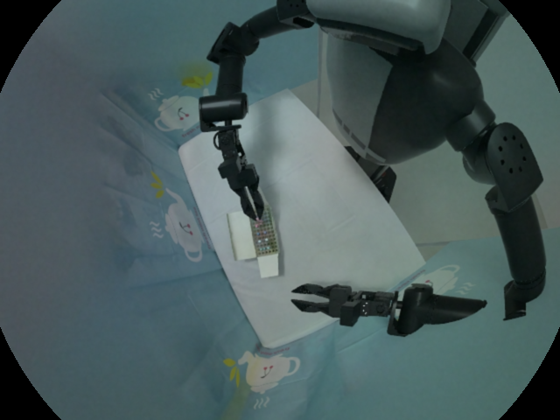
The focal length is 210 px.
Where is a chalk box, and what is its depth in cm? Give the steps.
Position in the image: (269, 269)
Opposite edges: (230, 238), (276, 228)
Size in the image = sqrt((276 - 230)^2 + (238 - 228)^2) = 47 px
Actual size: about 16.6 cm
Depth = focal length * actual size / size in the image = 210 * 16.6 / 47 = 74.2 cm
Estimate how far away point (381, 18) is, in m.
0.118
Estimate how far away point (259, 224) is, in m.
0.742
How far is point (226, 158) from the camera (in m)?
0.507
